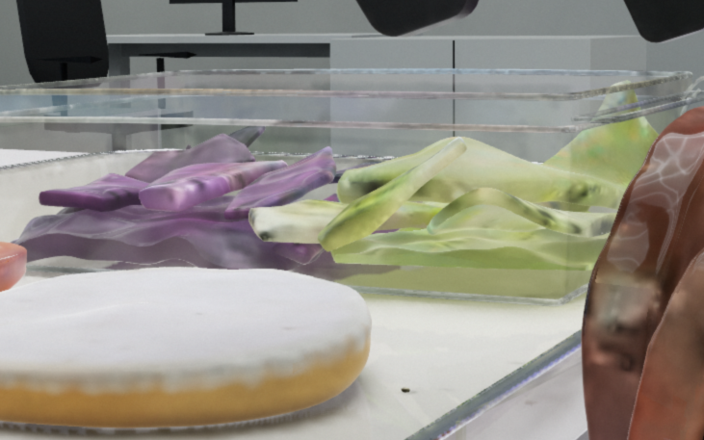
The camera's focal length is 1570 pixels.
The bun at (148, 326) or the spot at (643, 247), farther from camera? The bun at (148, 326).
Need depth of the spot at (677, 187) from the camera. 0.176 metres.
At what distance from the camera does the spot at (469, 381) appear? 0.315 metres.
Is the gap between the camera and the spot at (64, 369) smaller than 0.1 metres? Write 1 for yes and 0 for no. 0
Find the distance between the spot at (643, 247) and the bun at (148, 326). 0.145 metres.
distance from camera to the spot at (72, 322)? 0.304 metres.
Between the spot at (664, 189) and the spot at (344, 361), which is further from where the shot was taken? The spot at (344, 361).
